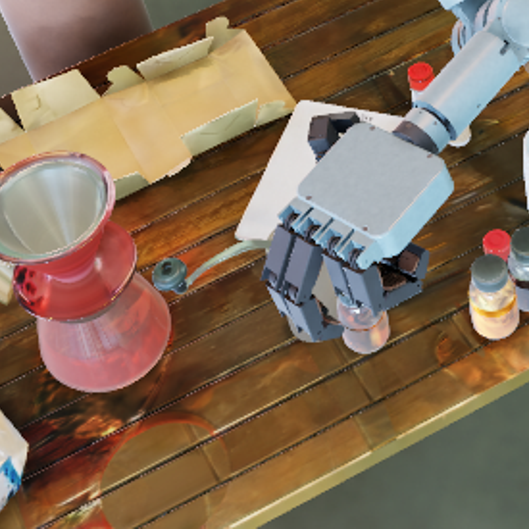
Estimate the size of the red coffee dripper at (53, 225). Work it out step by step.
True span ≈ 14.4 cm
Edges: (7, 169), (115, 300)
Span in pixels = √((115 − 7)² + (300 − 169)²) = 170 px
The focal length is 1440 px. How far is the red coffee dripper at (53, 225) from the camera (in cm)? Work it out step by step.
Depth = focal length × true span / span in pixels = 1440 × 14.4 / 170 = 122.0 cm
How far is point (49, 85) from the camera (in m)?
1.552
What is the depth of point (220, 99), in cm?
155.1
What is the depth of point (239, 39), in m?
1.602
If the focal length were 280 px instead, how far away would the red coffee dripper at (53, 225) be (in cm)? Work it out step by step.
Depth = focal length × true span / span in pixels = 280 × 14.4 / 170 = 23.7 cm
